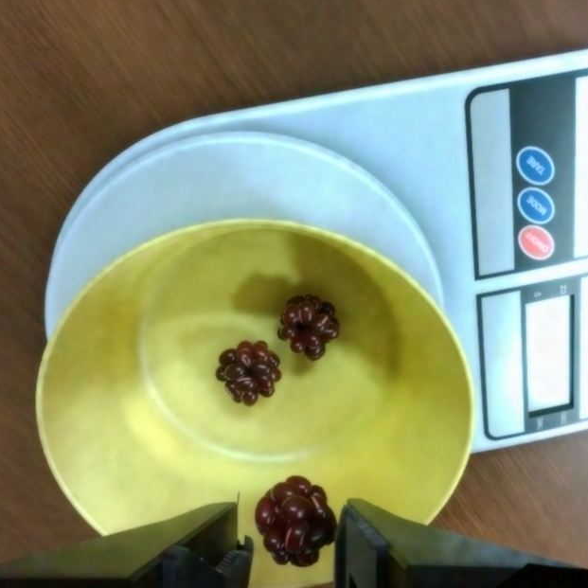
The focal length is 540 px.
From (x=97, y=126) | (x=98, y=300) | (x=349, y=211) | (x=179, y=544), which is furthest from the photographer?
(x=97, y=126)

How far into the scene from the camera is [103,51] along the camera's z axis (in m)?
0.191

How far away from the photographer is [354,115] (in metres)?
0.176

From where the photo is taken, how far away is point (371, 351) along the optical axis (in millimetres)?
190

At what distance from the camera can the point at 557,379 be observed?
0.224 meters

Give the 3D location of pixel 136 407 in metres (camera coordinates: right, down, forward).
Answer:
(-0.054, 0.039, 0.188)

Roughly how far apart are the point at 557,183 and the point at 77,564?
186 millimetres

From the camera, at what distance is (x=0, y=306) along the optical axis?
22.9 centimetres

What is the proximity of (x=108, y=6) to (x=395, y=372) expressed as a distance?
0.537ft

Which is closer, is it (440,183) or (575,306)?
(440,183)

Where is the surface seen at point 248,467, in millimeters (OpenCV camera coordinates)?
(-17, 64, 203)

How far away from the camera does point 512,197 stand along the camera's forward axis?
189mm

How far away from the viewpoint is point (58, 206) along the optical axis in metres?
0.213

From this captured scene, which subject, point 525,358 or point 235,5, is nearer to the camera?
point 235,5

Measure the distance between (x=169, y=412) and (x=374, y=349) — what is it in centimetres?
7.8

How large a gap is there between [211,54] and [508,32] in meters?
0.107

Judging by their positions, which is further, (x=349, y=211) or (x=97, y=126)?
(x=97, y=126)

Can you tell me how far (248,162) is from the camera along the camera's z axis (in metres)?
0.169

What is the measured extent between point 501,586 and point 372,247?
0.167 meters

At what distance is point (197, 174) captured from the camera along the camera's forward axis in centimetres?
17.0

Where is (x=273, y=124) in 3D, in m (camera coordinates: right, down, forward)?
(-0.007, -0.057, 0.177)

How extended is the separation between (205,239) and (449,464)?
0.099m

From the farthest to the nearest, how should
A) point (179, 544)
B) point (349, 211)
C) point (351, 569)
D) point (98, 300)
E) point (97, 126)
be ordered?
1. point (97, 126)
2. point (349, 211)
3. point (98, 300)
4. point (351, 569)
5. point (179, 544)
